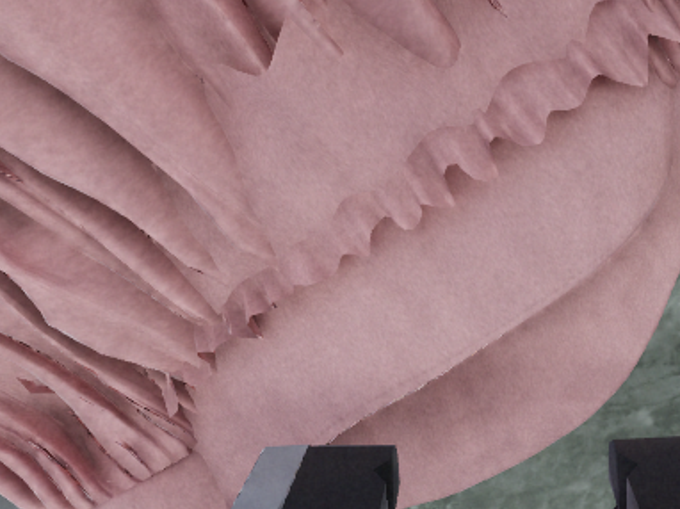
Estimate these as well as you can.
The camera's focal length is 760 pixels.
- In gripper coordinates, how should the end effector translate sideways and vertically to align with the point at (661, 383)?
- Move the gripper 73 millimetres right and 79 millimetres down.
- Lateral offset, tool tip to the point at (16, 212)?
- For the point at (16, 212): 107 millimetres left.
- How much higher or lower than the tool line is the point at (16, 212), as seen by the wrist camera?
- Just 15 millimetres up.
